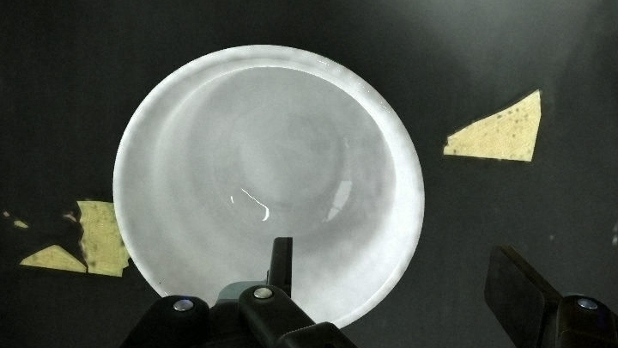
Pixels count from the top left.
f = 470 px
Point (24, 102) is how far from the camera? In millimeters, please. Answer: around 268 mm
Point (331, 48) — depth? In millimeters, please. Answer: around 249 mm
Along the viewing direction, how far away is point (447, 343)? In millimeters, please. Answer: around 294 mm
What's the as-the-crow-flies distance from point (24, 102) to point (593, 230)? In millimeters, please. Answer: around 331 mm
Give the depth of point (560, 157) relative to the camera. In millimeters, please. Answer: around 257 mm
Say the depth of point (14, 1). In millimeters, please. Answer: around 253 mm
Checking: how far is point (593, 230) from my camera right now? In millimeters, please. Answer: around 268 mm
